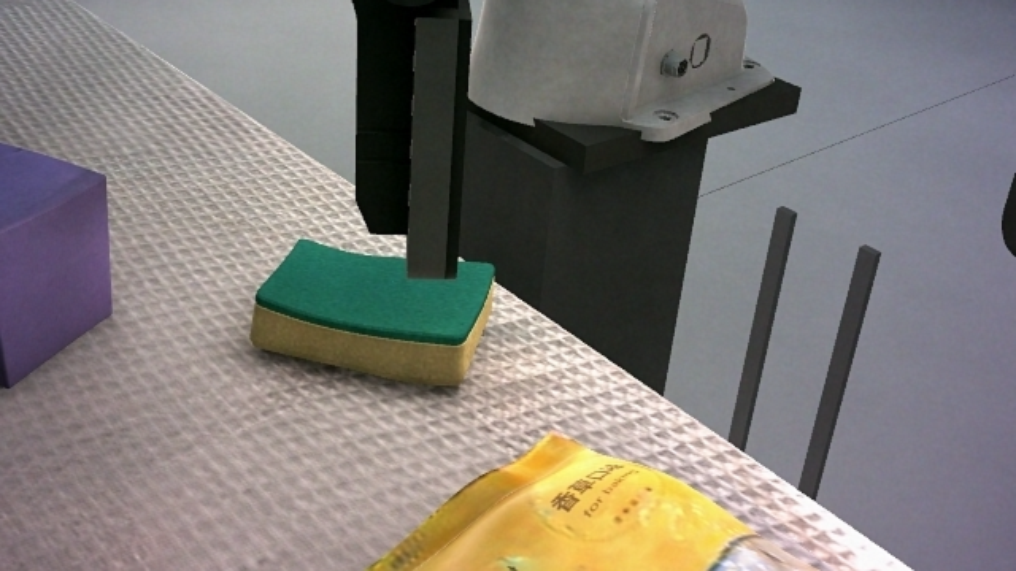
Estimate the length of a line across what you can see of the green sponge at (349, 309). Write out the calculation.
True span ≈ 9.9 cm
Edges: (255, 297), (484, 327)
Apparent span = √((484 - 255)² + (327 - 297)²) = 231 px
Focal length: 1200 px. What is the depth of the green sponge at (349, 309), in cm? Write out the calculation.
Depth = focal length × true span / apparent span = 1200 × 9.9 / 231 = 51.4 cm
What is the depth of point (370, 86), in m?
0.148
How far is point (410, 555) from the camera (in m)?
0.391
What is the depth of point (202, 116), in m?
0.749
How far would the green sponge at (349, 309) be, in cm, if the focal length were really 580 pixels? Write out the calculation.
Depth = focal length × true span / apparent span = 580 × 9.9 / 231 = 24.9 cm
